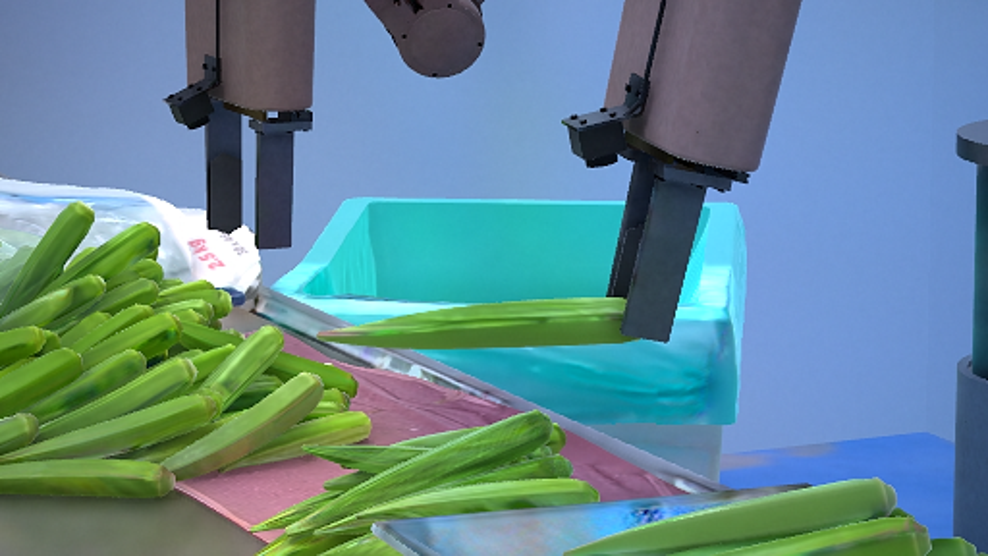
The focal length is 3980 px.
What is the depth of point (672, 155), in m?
2.006
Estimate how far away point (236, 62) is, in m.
2.756
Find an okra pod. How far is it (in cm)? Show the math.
Pixel: (527, 329)
Endpoints: (326, 331), (623, 319)
Size in pixels = √((623 - 326)² + (331 - 319)²) = 297 px
Physical size ≈ 15.5 cm
Depth = focal length × physical size / size in pixels = 3980 × 15.5 / 297 = 207.7 cm
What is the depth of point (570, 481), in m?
2.266
